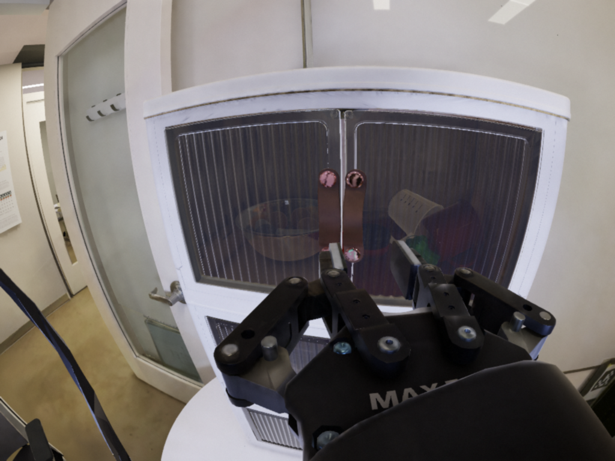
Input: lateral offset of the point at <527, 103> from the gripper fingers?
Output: 0.157 m to the right
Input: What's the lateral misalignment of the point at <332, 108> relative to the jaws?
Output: 0.014 m to the left
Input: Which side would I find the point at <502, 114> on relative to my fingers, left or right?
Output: right
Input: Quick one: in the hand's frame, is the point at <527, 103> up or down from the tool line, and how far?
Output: 0.124 m up
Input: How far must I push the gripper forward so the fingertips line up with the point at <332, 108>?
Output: approximately 0.085 m
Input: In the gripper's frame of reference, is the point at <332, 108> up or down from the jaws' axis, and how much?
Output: 0.100 m up
